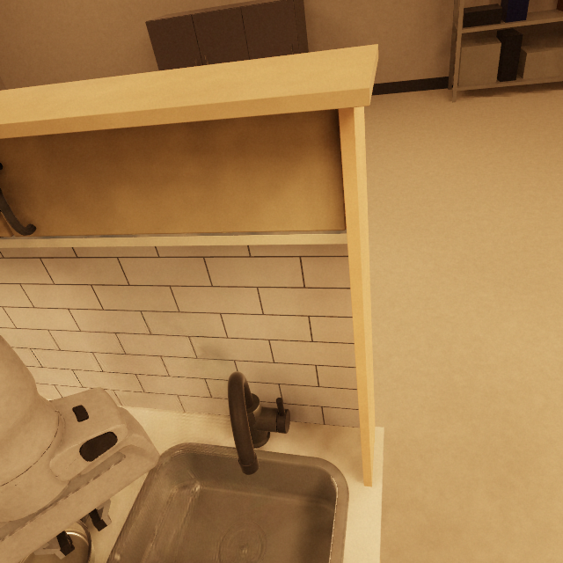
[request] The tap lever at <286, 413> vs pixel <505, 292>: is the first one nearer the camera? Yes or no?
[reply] yes
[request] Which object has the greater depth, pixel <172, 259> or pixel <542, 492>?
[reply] pixel <542, 492>
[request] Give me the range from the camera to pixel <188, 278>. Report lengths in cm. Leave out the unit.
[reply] 46.5
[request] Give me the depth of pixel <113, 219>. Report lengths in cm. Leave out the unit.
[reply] 35.8
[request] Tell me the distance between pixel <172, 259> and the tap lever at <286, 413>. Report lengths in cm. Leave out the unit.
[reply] 22.7
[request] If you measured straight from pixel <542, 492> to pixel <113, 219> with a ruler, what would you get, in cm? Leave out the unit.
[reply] 123.8
